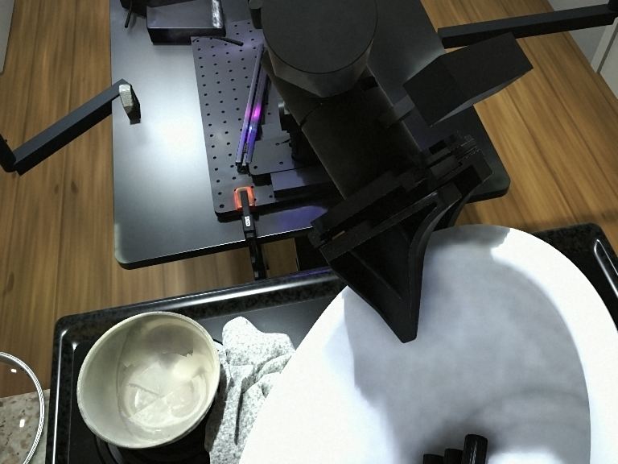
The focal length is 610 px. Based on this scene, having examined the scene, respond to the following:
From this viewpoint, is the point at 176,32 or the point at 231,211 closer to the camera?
the point at 231,211

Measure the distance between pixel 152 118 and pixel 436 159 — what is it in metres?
0.836

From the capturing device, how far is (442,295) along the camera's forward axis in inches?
15.54

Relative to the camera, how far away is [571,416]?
384mm

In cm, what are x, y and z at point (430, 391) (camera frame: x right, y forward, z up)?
(8.9, 44.4, -11.6)

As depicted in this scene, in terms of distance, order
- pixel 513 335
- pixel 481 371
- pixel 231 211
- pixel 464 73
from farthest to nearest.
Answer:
pixel 231 211, pixel 481 371, pixel 513 335, pixel 464 73

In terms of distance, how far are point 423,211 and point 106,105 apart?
899 mm

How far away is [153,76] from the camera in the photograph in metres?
1.146

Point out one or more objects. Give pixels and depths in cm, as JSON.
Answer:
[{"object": "cream ceramic bowl", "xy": [146, 395], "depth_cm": 72.8}]

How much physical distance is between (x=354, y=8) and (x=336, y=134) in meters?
0.084

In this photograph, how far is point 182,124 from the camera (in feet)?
3.507

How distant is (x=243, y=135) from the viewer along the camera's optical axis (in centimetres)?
97.9

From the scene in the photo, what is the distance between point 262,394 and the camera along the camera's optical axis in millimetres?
681

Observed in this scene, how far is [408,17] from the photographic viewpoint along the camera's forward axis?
1.188 m

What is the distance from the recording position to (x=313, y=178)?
0.927 meters

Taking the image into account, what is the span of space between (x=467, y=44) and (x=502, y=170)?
352 mm

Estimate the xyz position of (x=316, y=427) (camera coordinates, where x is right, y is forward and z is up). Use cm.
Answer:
(0.5, 43.8, -14.0)

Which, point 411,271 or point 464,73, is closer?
point 464,73
